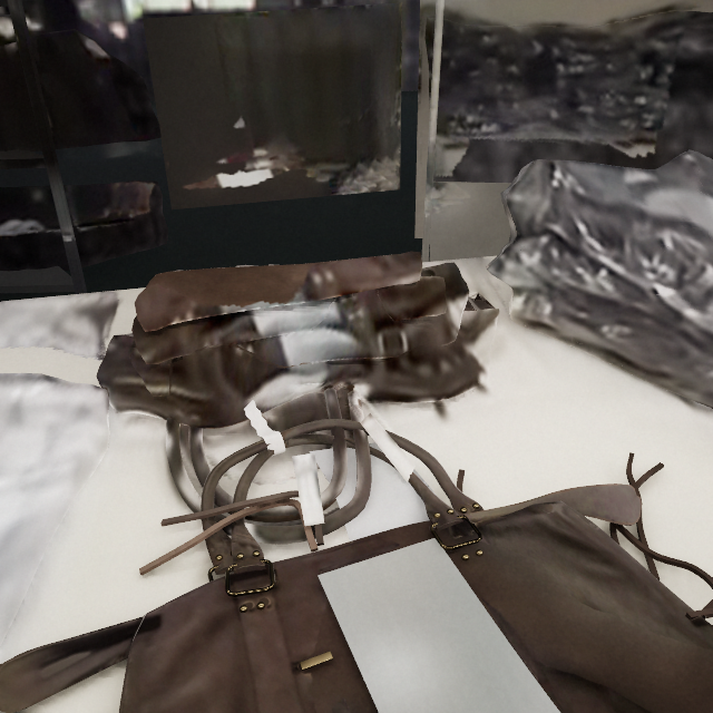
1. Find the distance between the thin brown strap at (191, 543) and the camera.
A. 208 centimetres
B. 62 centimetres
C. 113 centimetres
B
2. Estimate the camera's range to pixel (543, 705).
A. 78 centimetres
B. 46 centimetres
B
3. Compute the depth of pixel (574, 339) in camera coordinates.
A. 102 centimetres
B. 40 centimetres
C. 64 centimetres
A
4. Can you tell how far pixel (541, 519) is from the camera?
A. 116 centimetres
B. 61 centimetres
B
